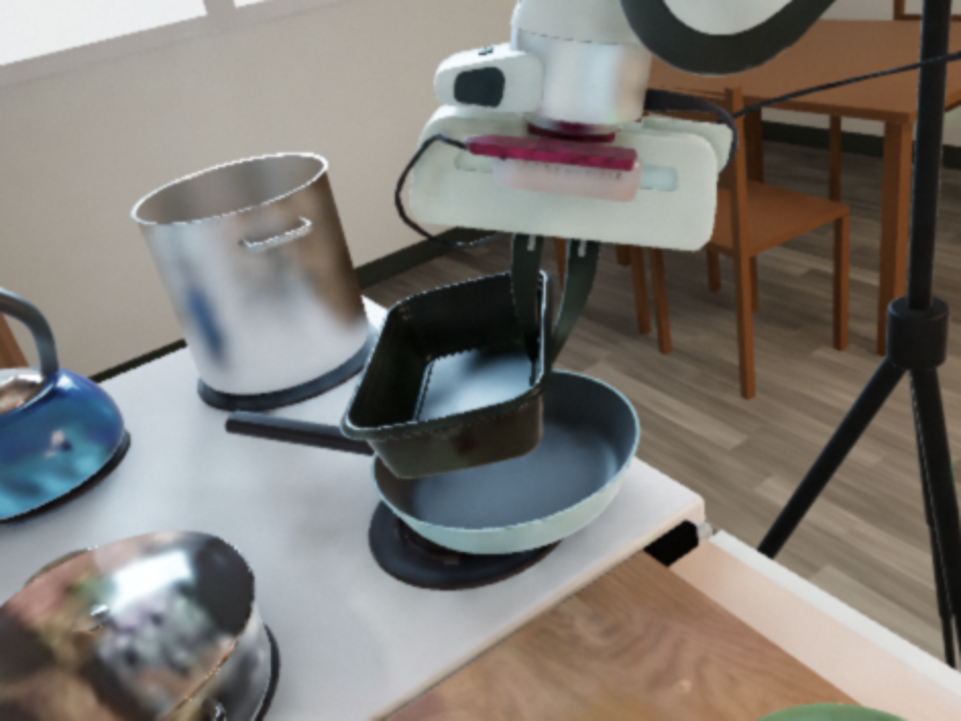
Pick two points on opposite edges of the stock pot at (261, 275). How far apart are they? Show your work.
Real size ≈ 21.6 cm
Edges: (169, 299), (349, 251)
Size in the image = sqrt((349 - 169)^2 + (299 - 251)^2) = 186 px
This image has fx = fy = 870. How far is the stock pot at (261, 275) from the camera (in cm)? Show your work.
Depth = focal length * real size / size in the image = 870 * 21.6 / 186 = 101.0 cm
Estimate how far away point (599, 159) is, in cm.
49.3
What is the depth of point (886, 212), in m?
2.325
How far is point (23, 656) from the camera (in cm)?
58.5
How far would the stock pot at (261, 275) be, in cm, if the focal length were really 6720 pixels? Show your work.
Depth = focal length * real size / size in the image = 6720 * 21.6 / 186 = 780.4 cm
